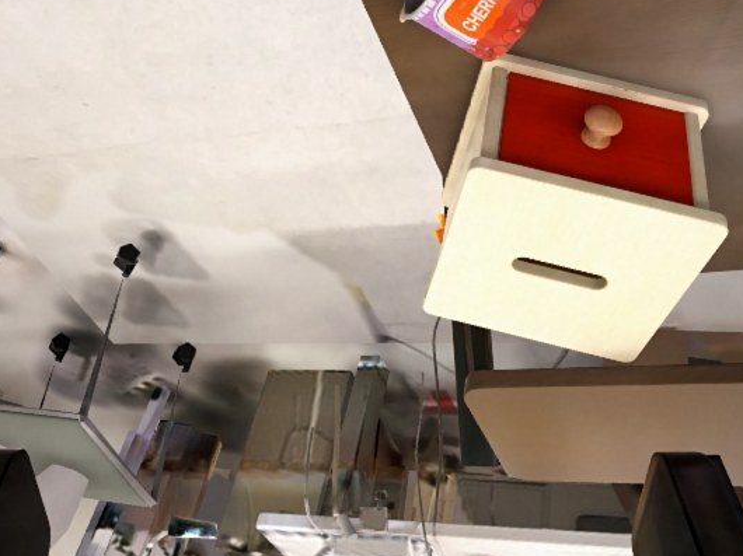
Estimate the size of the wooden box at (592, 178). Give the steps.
Actual span ≈ 18.2 cm
Edge pixels: (551, 344), (618, 79)
Span in pixels = sqrt((618 - 551)^2 + (344 - 79)^2) = 273 px
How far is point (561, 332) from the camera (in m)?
0.554
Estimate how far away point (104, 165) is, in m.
1.876
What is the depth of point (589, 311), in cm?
53.2
